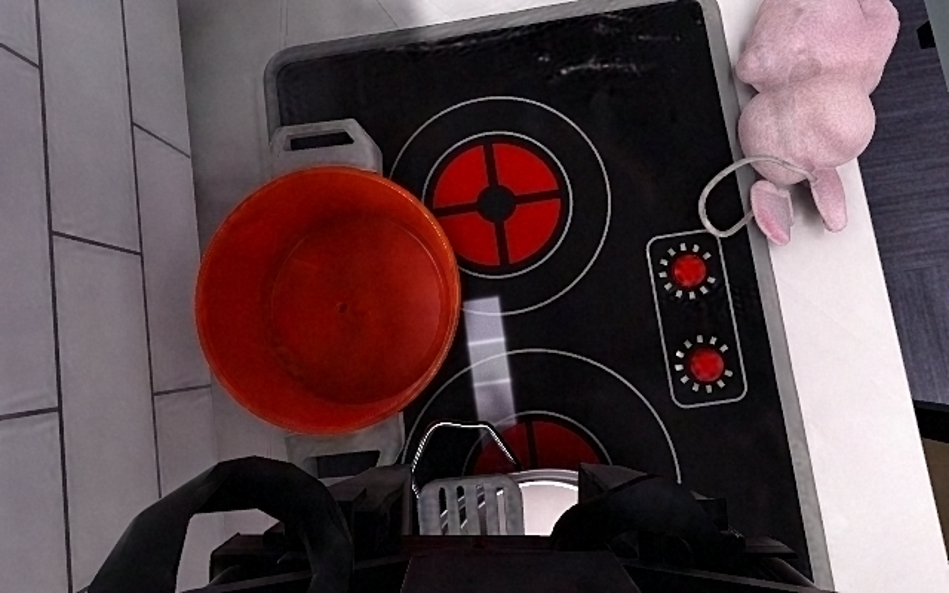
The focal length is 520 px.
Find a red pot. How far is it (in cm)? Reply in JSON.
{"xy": [307, 257], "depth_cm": 20.4}
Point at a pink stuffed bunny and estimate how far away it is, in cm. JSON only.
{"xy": [799, 91], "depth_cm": 18.3}
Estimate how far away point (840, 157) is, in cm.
18.4
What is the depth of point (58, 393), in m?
0.137
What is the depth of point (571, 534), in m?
0.078
